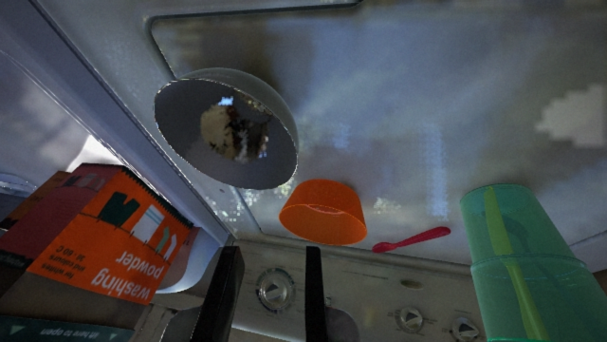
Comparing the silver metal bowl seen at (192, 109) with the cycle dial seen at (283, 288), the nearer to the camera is the silver metal bowl.
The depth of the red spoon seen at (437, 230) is 32.3 cm.
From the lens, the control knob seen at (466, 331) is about 40.9 cm away.
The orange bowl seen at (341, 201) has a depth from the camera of 25.9 cm.
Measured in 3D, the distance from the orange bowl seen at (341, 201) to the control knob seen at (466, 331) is 39.6 cm.
